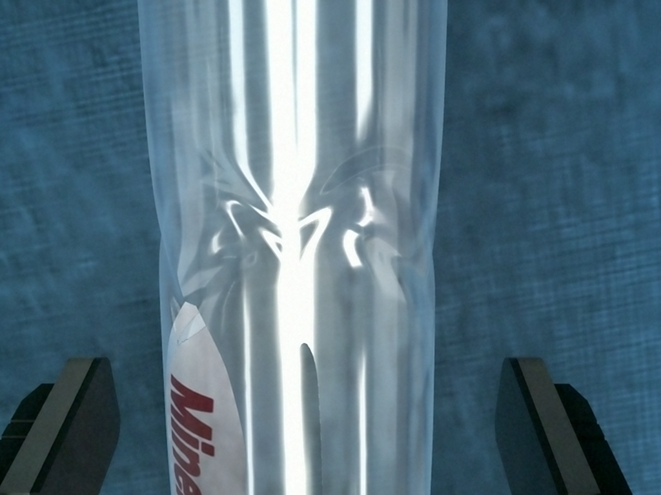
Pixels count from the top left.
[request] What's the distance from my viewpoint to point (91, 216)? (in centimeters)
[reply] 18.6 cm
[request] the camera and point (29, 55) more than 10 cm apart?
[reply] yes
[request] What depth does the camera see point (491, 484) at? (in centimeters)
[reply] 21.0 cm
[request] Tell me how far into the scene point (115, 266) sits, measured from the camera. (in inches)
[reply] 7.5 in
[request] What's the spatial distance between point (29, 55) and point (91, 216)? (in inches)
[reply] 1.7 in
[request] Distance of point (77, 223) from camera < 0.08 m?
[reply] no
